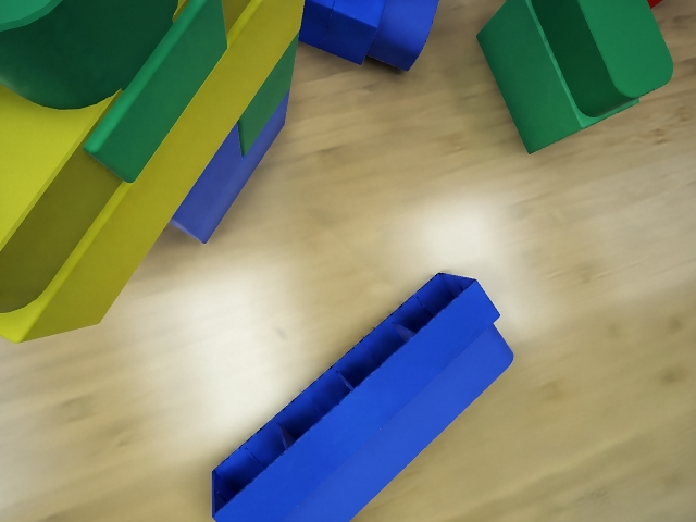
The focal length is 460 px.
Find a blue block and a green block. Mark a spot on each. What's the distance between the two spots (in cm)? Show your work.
Blue block: pixel (271, 476), depth ~ 15.8 cm
Green block: pixel (609, 49), depth ~ 16.5 cm
Difference in the image plane ~ 19.3 cm
Depth difference = 16.5 - 15.8 = 0.7 cm
Total distance = sqrt(difference in the image plane**2 + depth difference**2) = sqrt(19.3**2 + 0.7**2) = 19.3 cm
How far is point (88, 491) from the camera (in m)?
0.18
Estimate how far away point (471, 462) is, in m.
0.21
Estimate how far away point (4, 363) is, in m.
0.17
